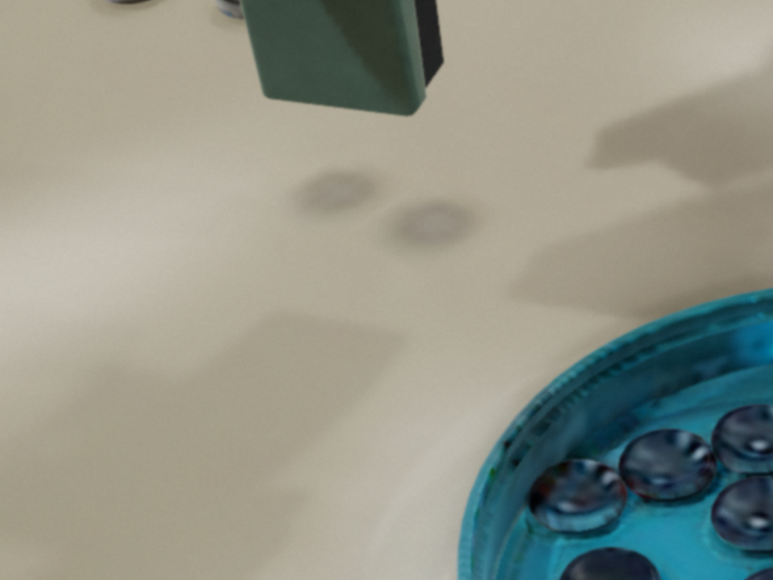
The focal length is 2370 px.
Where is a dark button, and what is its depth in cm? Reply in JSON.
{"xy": [576, 492], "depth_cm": 31.4}
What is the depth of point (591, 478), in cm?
31.6
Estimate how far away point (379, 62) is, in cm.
30.7
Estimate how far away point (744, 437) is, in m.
0.322
